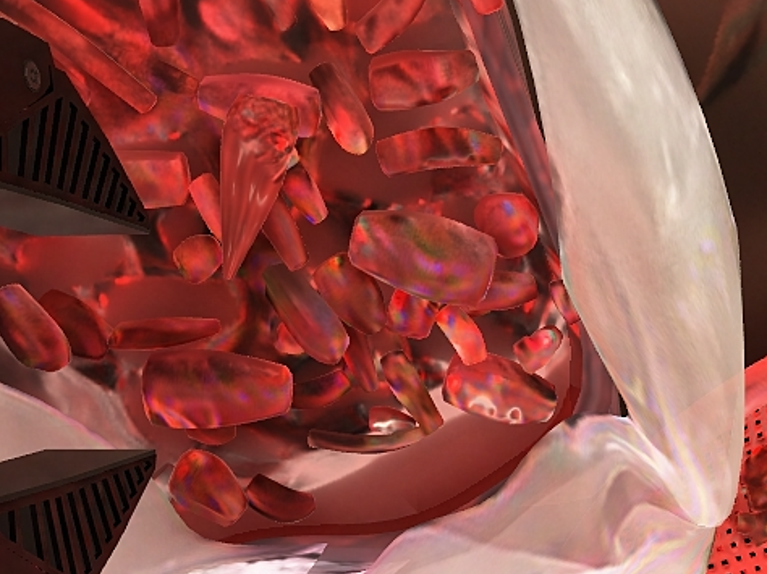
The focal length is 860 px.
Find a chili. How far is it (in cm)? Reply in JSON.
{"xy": [227, 401], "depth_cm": 24.5}
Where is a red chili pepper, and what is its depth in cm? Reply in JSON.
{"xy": [245, 157], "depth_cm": 24.3}
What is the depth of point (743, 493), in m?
0.36
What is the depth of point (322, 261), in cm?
26.8
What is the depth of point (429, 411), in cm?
26.5
